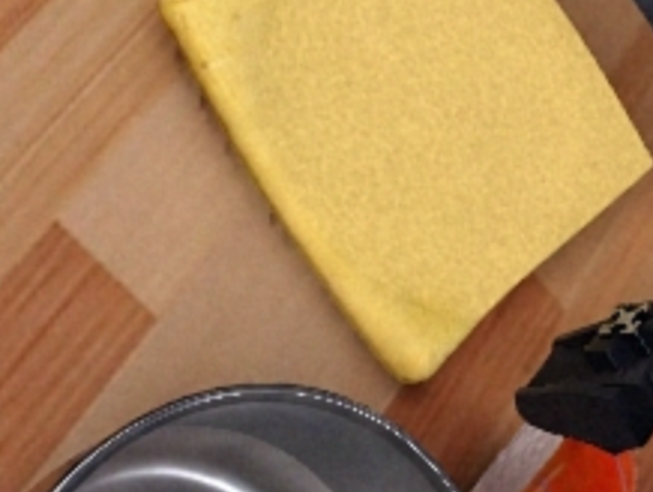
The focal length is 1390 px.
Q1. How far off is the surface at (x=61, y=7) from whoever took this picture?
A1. Approx. 29.3 cm.

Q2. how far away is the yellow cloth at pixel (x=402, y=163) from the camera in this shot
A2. Approx. 33.1 cm.

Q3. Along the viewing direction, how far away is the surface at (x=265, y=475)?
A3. Approx. 30.2 cm.

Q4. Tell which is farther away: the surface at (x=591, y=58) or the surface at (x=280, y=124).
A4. The surface at (x=591, y=58).

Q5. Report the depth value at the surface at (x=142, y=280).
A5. Approx. 29.7 cm.

